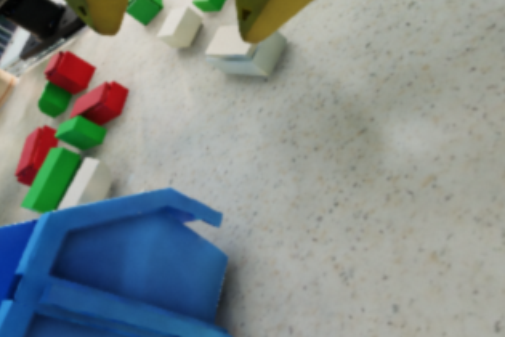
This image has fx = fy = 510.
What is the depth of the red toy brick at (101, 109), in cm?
52.5
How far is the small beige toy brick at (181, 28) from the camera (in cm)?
48.6
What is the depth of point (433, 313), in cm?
20.9
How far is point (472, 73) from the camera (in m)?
0.256
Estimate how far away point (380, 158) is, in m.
0.268
